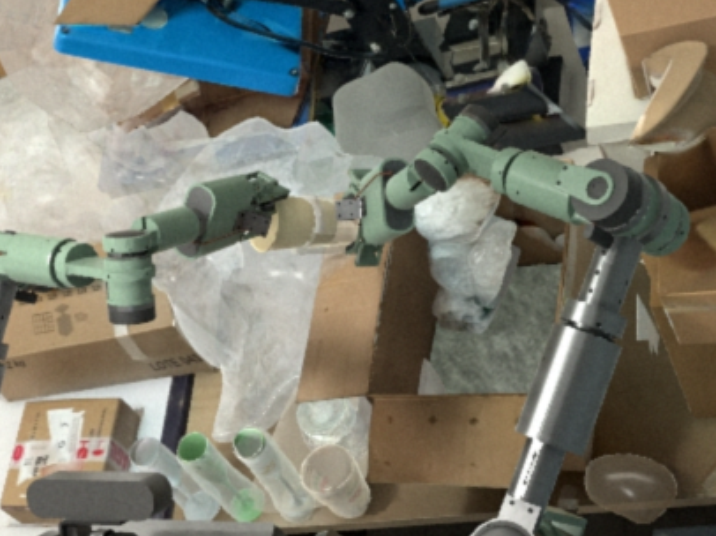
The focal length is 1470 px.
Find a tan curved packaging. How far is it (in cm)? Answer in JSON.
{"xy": [679, 81], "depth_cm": 184.6}
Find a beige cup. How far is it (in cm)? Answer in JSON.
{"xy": [290, 224], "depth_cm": 197.7}
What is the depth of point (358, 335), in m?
2.182
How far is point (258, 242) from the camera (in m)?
2.025
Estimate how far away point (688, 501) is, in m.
2.104
